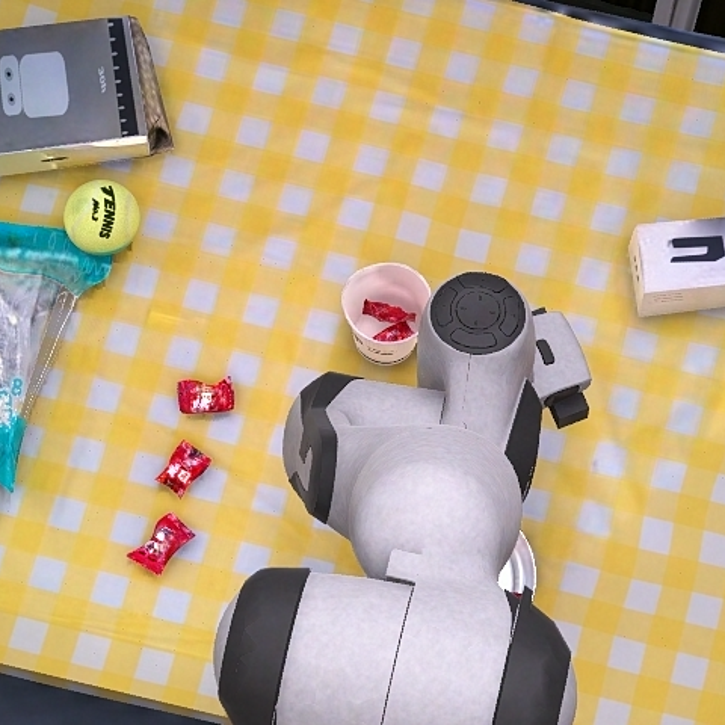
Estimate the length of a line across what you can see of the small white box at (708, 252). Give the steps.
Real size ~ 8.0 cm
Edges: (705, 219), (713, 308)
Size in pixels = sqrt((713 - 705)**2 + (308 - 219)**2) = 89 px
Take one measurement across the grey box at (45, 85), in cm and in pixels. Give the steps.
Real size ~ 12.8 cm
Edges: (38, 26), (56, 169)
Size in pixels = sqrt((56 - 38)**2 + (169 - 26)**2) = 144 px
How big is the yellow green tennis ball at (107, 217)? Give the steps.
Real size ~ 6.6 cm
Edges: (63, 217), (140, 217)
Size in pixels = 140 - 63 = 77 px
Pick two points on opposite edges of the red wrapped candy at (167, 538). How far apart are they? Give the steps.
Real size ~ 5.0 cm
Edges: (142, 566), (182, 523)
Size in pixels = sqrt((182 - 142)**2 + (566 - 523)**2) = 59 px
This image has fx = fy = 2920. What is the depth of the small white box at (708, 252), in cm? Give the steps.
Distance = focal length * real size / size in pixels = 2920 * 8.0 / 89 = 262.5 cm
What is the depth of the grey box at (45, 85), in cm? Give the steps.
Distance = focal length * real size / size in pixels = 2920 * 12.8 / 144 = 259.6 cm
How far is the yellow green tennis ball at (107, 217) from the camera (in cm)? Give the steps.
Distance = focal length * real size / size in pixels = 2920 * 6.6 / 77 = 250.3 cm
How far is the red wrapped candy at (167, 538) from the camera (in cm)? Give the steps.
Distance = focal length * real size / size in pixels = 2920 * 5.0 / 59 = 247.5 cm
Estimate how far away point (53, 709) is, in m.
2.790
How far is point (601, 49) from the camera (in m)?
2.646
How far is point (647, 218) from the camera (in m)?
2.592
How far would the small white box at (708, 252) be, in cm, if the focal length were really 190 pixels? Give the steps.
Distance = focal length * real size / size in pixels = 190 * 8.0 / 89 = 17.1 cm
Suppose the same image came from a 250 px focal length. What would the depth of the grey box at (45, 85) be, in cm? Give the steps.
Distance = focal length * real size / size in pixels = 250 * 12.8 / 144 = 22.2 cm
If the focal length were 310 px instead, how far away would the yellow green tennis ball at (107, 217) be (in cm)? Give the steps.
Distance = focal length * real size / size in pixels = 310 * 6.6 / 77 = 26.6 cm
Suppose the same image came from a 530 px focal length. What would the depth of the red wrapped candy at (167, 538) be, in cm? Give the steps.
Distance = focal length * real size / size in pixels = 530 * 5.0 / 59 = 44.9 cm
